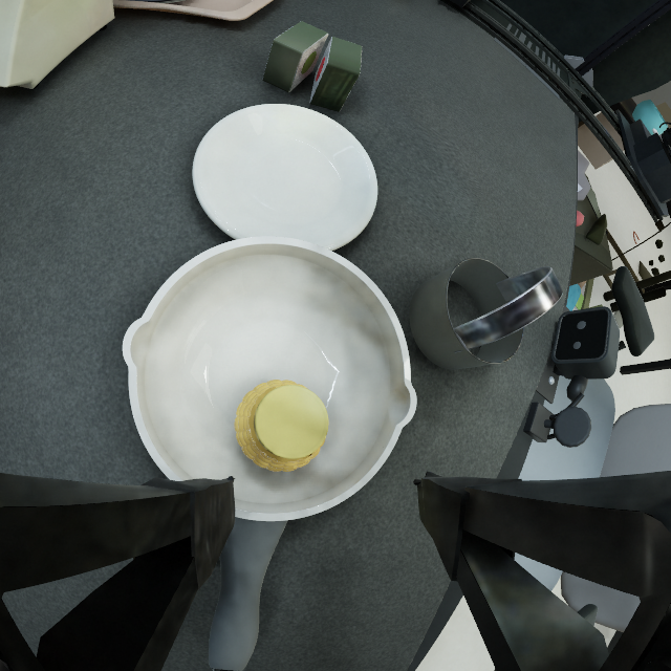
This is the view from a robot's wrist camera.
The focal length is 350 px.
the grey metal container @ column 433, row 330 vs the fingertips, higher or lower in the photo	Higher.
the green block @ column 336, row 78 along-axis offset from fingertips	8.6 cm.
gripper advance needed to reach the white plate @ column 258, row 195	8.1 cm.
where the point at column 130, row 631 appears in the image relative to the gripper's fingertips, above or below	Below.
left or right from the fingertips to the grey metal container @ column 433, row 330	Right.
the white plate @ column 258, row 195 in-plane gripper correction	Left 3.7 cm / up 11.2 cm.
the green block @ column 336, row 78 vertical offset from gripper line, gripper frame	Up 19.3 cm.
